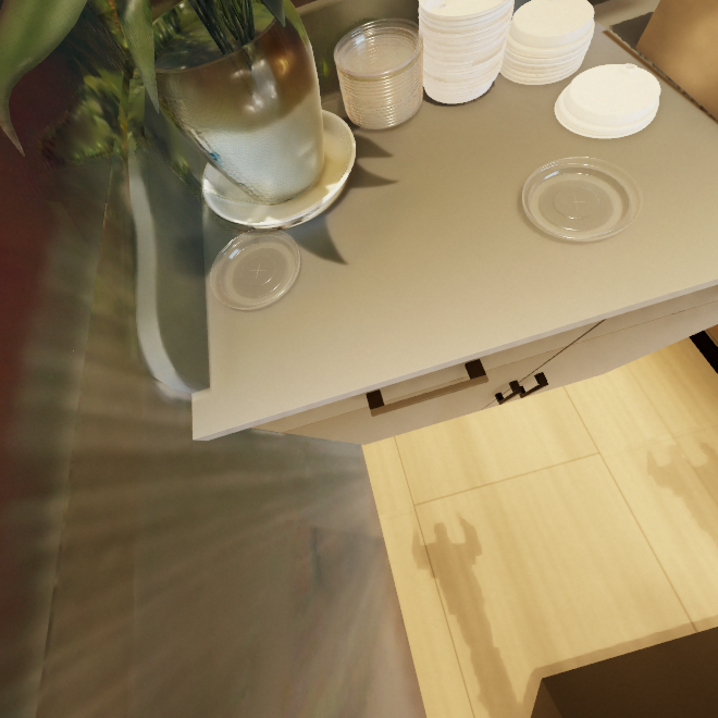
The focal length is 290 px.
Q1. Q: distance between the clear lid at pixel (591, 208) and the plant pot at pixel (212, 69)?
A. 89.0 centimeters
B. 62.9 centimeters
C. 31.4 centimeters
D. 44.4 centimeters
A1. C.

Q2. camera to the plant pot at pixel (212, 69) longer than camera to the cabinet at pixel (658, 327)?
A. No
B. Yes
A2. A.

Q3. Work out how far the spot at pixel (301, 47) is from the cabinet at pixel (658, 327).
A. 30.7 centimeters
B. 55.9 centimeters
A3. B.

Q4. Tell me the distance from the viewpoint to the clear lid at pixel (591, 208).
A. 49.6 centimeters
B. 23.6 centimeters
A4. B.

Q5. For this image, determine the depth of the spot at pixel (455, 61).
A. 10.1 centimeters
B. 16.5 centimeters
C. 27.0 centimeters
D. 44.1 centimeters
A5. C.

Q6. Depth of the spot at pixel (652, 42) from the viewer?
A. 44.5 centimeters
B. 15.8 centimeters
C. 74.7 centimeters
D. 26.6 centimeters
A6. D.

